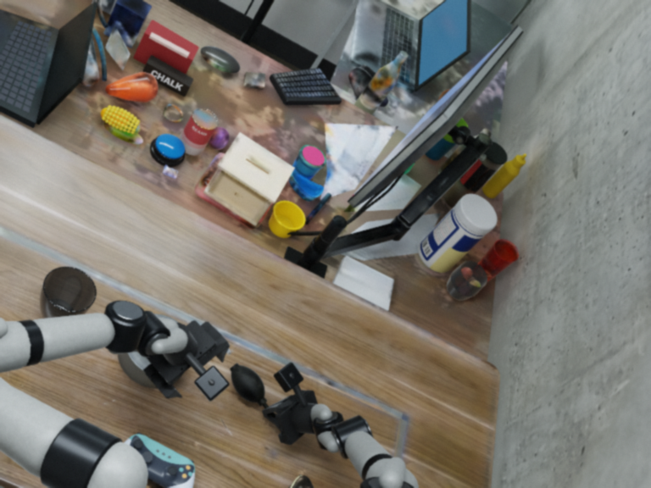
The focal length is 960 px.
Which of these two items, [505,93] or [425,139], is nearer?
[425,139]

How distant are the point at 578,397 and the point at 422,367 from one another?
0.386 meters

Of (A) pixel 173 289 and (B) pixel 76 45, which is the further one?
(B) pixel 76 45

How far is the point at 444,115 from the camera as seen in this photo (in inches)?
80.51

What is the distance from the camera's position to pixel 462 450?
210.6 centimetres

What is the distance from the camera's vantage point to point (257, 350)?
2.002m

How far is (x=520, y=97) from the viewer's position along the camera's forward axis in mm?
3156

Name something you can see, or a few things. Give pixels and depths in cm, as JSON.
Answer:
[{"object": "computer mouse", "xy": [225, 62], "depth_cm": 253.9}, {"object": "red box", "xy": [184, 54], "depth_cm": 239.4}, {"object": "bottle", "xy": [378, 91], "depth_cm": 279.3}, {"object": "keyboard", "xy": [308, 84], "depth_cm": 266.3}, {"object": "wooden box", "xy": [253, 194], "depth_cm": 216.4}, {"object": "black laptop", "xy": [33, 71], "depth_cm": 223.1}]

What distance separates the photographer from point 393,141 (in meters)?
2.734

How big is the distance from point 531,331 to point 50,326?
1.278 m

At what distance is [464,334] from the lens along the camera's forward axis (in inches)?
95.52

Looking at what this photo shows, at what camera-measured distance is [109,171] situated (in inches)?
82.25

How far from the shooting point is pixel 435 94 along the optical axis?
3.133 meters

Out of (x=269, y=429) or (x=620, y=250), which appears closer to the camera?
(x=269, y=429)

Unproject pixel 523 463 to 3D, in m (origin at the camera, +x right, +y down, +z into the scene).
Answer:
(0.416, 0.462, 2.009)

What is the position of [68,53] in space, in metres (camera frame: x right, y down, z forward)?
(-0.586, -0.433, 2.178)

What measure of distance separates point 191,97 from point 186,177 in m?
0.270

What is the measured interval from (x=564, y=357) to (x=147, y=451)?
917 mm
